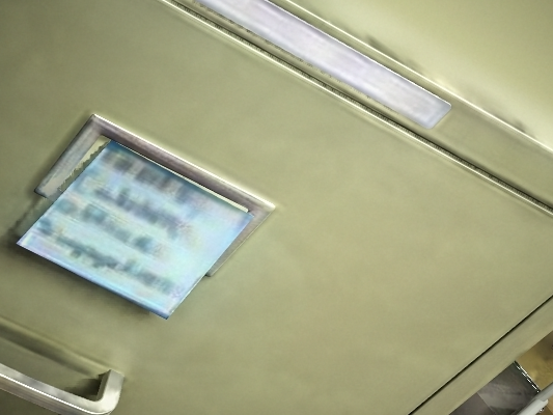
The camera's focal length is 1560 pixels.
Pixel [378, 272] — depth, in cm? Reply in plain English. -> It's roughly 69.0 cm from the lens.
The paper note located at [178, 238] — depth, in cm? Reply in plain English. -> It's roughly 67.7 cm from the lens.
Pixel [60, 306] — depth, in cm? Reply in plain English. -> It's roughly 72.0 cm from the lens.
